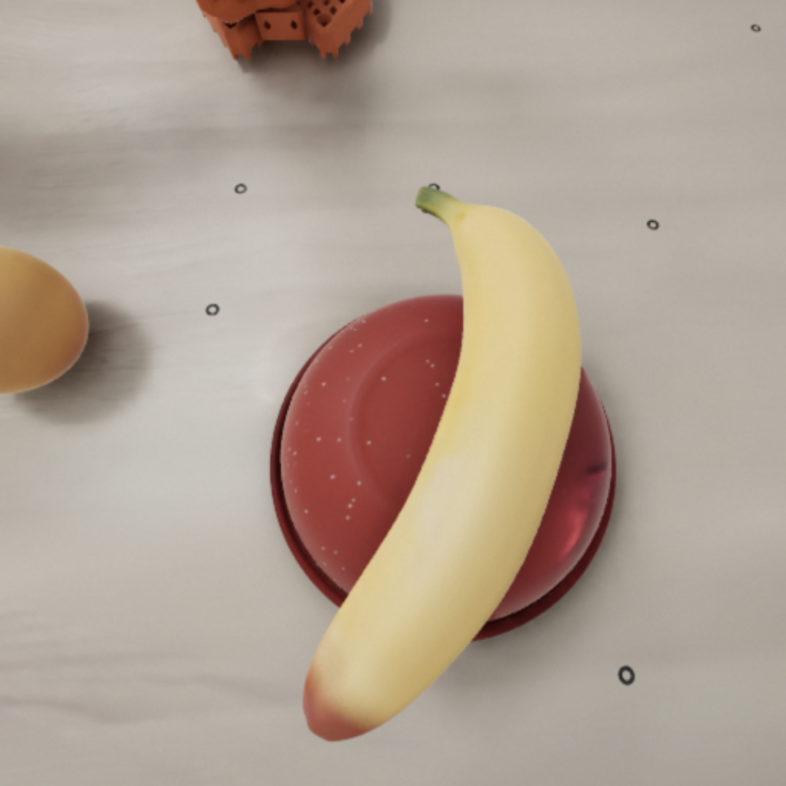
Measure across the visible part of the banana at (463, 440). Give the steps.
True size: about 14.8 cm
Opposite edges: (401, 711), (516, 214)
Size in the image = sqrt((516 - 401)^2 + (711 - 214)^2) = 510 px
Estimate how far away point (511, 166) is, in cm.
25.7
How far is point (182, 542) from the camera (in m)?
0.19
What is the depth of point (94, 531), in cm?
18.8
